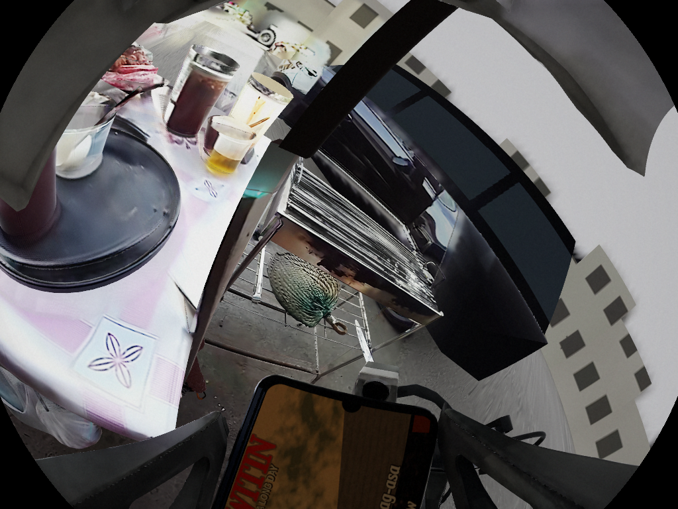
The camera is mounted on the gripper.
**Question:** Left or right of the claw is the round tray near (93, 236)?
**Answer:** Left, as far as I can tell.

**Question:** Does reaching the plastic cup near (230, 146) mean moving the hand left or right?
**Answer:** Left, I think.

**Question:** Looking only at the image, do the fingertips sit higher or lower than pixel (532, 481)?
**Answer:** The fingertips are higher in the image.

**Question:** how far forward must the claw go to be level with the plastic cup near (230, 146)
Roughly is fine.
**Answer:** Around 12 inches forward.

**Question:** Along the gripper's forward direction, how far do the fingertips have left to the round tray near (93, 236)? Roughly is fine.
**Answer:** Approximately 4 inches.

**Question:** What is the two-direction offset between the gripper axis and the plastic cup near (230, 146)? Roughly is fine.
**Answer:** Move 7 inches left and 8 inches up.

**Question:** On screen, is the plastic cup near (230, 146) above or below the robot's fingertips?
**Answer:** The plastic cup near (230, 146) appears above the robot's fingertips in the image.

